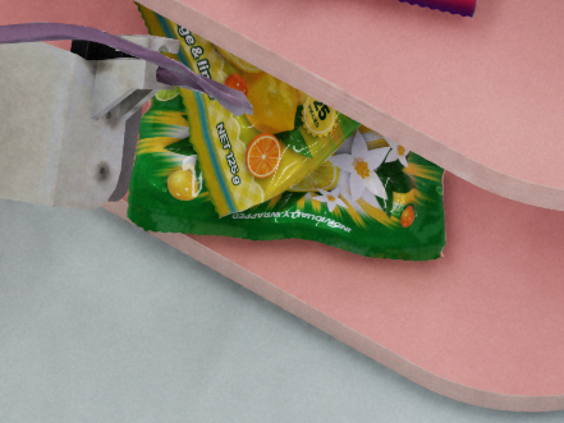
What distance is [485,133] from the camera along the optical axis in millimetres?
1001

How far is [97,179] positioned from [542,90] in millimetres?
170

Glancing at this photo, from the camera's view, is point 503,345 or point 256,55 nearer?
point 256,55

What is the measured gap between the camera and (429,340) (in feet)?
3.76

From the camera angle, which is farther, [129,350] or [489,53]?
[129,350]

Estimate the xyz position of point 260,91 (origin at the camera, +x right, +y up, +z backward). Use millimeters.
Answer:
(-9, 50, -1150)

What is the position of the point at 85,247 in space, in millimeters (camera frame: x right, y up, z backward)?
(-85, -15, -1188)

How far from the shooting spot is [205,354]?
1167 mm

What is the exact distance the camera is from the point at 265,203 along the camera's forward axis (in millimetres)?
1156

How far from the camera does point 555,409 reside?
1.15 m

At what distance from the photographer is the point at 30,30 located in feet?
2.54

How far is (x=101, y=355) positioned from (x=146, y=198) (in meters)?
0.07

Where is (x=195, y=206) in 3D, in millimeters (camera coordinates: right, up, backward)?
(-37, 2, -1162)

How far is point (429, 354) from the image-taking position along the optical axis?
1142 millimetres

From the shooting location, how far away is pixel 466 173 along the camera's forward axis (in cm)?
100.3

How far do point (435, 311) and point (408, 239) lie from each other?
1.27 inches

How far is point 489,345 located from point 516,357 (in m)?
0.01

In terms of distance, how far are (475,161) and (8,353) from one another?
0.26 metres

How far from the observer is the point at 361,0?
1026mm

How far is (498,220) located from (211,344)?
13.3cm
